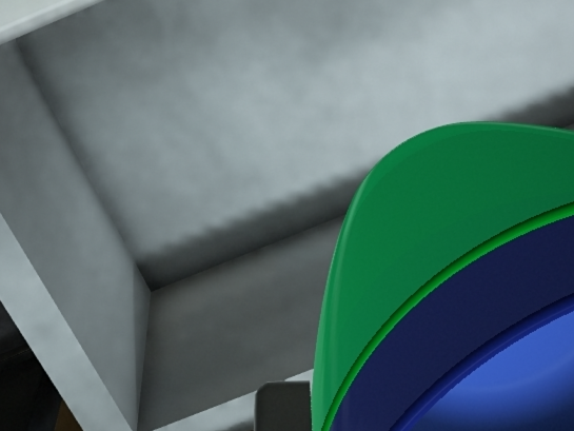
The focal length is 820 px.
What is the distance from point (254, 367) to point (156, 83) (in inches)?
4.40

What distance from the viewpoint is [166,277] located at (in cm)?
33.2

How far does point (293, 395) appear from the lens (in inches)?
3.69

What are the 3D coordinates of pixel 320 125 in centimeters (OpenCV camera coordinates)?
(1.3, -3.4, 31.3)

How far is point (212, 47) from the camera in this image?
0.297 metres

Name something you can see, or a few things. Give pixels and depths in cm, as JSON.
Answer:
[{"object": "green cup", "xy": [426, 214], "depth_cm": 10.2}]

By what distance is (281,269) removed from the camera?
30.8 cm

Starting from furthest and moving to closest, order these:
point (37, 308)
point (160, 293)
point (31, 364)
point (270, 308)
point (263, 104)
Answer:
point (31, 364)
point (160, 293)
point (263, 104)
point (270, 308)
point (37, 308)

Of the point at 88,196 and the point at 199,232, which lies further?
the point at 199,232

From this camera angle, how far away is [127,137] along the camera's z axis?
1.007ft

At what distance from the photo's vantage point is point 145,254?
12.87 inches

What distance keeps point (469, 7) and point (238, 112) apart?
3.67 inches

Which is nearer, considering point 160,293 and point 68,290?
point 68,290

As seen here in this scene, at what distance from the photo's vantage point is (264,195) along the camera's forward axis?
1.056 ft

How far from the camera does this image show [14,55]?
0.281 m

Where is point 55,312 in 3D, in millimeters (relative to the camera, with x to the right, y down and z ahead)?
(-65, 27, 229)

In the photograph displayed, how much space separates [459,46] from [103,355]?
170mm

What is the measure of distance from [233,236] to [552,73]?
0.139 metres
